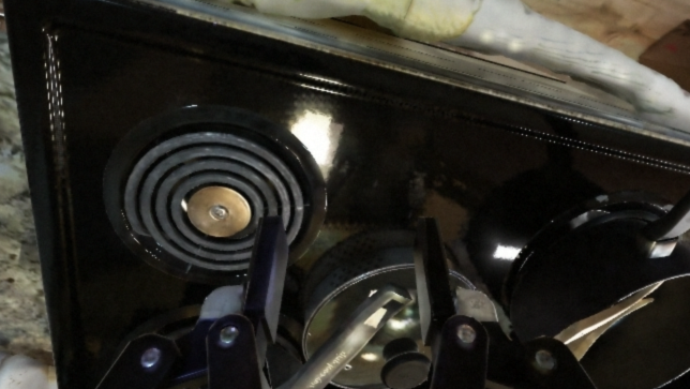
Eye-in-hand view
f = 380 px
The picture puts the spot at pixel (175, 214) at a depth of 335 mm.
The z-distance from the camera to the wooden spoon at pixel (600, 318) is 295 mm.
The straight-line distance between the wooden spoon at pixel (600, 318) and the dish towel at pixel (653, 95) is 289 mm.
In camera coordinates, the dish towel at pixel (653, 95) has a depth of 427 mm.
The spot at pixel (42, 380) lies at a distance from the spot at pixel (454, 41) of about 612 mm.
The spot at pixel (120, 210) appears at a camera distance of 332 mm.
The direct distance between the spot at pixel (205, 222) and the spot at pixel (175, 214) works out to 25 mm.
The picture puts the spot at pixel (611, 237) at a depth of 381 mm.
